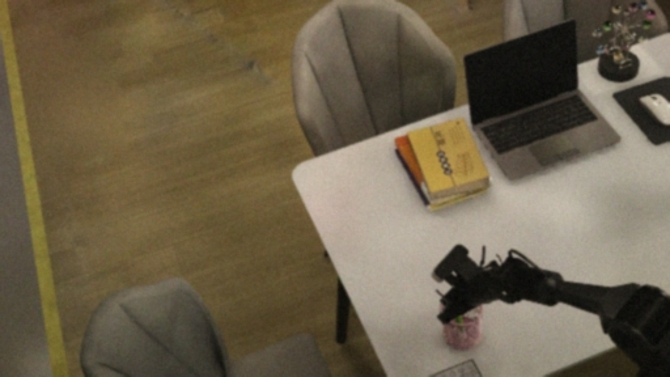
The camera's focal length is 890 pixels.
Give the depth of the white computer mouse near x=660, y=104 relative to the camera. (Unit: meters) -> Relative to the camera, the white computer mouse near x=660, y=104 sits at a depth of 2.15 m.
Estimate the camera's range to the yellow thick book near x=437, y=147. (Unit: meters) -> The yellow thick book near x=437, y=147 has a depth from the camera of 2.09 m.
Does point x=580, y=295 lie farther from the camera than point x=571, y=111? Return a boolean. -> False
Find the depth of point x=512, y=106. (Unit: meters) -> The camera depth at point x=512, y=106 is 2.20 m.
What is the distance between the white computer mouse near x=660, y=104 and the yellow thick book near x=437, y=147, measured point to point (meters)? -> From the white computer mouse near x=660, y=104 to the yellow thick book near x=437, y=147 it is 0.56 m.
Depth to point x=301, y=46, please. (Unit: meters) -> Point x=301, y=46 appears at a camera distance of 2.30 m.
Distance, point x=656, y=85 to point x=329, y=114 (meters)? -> Measured point to point, point x=656, y=85 and point x=329, y=114 are 0.84 m apart.
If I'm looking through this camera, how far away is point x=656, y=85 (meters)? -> The camera sees point x=656, y=85 at a depth of 2.23 m.
